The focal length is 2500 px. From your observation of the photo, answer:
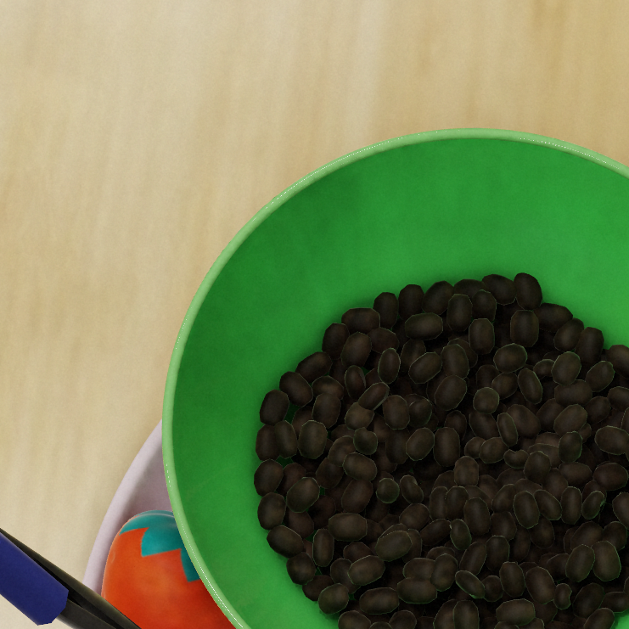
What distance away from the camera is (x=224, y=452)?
662 mm

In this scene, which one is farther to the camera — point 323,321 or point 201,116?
point 201,116

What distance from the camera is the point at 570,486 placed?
26.31 inches

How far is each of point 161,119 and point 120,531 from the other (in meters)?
0.137

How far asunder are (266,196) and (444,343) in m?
0.072

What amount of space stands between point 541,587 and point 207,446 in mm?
95

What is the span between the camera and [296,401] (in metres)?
0.681

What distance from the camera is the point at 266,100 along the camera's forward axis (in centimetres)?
73.4

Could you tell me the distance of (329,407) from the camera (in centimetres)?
68.0

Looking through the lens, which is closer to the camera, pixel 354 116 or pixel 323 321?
pixel 323 321

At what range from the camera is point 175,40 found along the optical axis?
2.433ft

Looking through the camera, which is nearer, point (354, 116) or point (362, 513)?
point (362, 513)

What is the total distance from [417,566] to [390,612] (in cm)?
1.9

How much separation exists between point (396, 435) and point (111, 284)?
99 mm

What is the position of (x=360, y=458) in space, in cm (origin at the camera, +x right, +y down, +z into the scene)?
(1.2, 3.9, 67.4)

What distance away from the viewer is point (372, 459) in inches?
26.89

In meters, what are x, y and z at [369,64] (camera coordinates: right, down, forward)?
(0.016, -0.073, 0.736)

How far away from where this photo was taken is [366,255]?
68.1 centimetres

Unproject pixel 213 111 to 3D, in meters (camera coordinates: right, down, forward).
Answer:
(-0.030, -0.059, 0.734)

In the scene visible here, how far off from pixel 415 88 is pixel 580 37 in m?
0.051

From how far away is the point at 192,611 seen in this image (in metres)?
0.649
